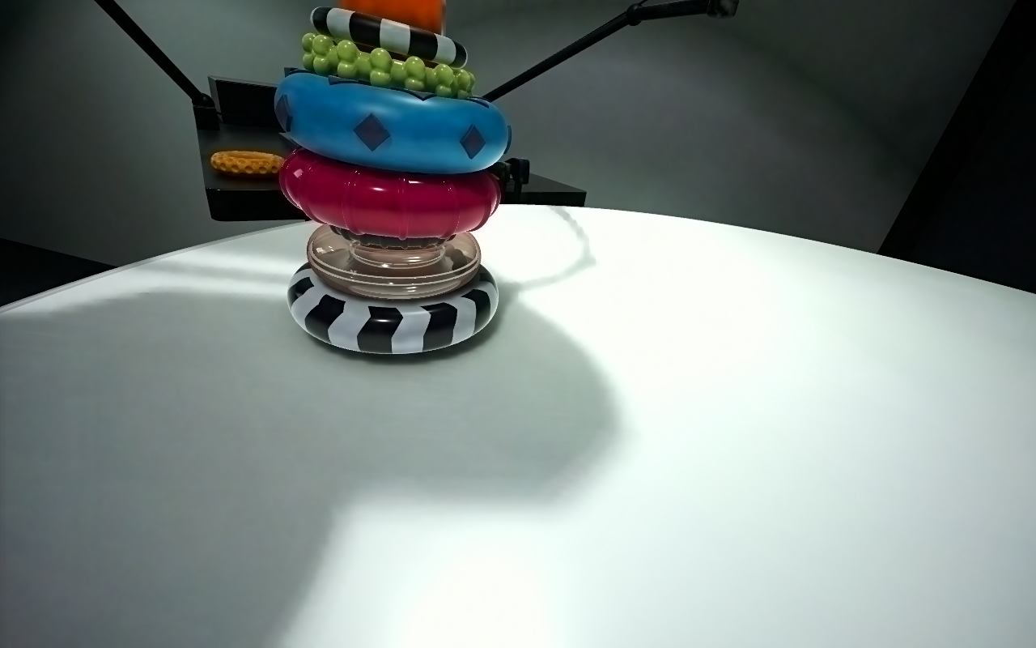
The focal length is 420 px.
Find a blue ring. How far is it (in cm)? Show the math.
Position in the image: (480, 142)
Edge pixels: (274, 109), (509, 145)
Size in the image = √((509 - 274)² + (145 - 109)²) = 238 px
True size ≈ 8.9 cm
Distance = focal length · true size / size in the image = 420 · 8.9 / 238 = 15.7 cm
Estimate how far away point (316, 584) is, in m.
0.104
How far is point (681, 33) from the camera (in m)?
1.446
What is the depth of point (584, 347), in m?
0.228
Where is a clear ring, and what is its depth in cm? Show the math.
Position in the image: (334, 262)
Edge pixels: (307, 259), (478, 268)
Size in the image = √((478 - 307)² + (268 - 259)²) = 171 px
True size ≈ 7.6 cm
Distance = focal length · true size / size in the image = 420 · 7.6 / 171 = 18.7 cm
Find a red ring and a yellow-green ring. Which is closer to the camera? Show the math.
Red ring: at (460, 206), depth ≈ 16.9 cm
Yellow-green ring: at (324, 49), depth ≈ 14.9 cm
Depths: 14.9 < 16.9
Closer to the camera: yellow-green ring
